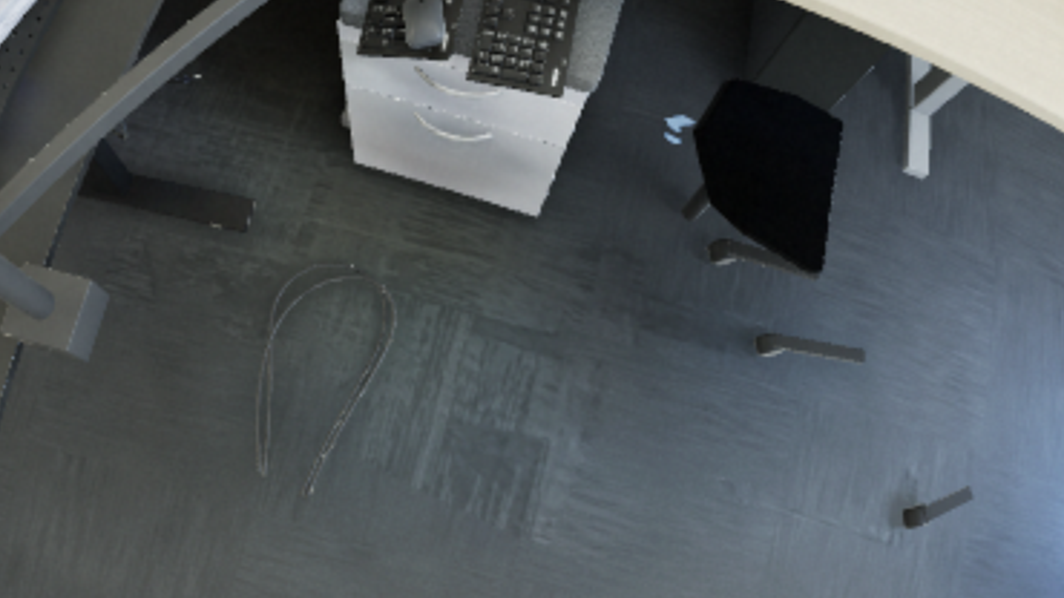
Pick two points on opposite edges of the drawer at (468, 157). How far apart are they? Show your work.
Real size ~ 38.3 cm
Endpoints: (351, 122), (551, 182)
Size in pixels = sqrt((551 - 351)**2 + (182 - 122)**2) = 209 px
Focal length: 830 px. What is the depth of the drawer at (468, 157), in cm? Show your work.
Distance from the camera = focal length * real size / size in pixels = 830 * 38.3 / 209 = 152.1 cm
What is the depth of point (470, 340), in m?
1.59
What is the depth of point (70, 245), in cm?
154.3
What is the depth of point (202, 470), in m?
1.50
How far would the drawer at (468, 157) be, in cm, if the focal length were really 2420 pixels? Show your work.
Distance from the camera = focal length * real size / size in pixels = 2420 * 38.3 / 209 = 443.5 cm
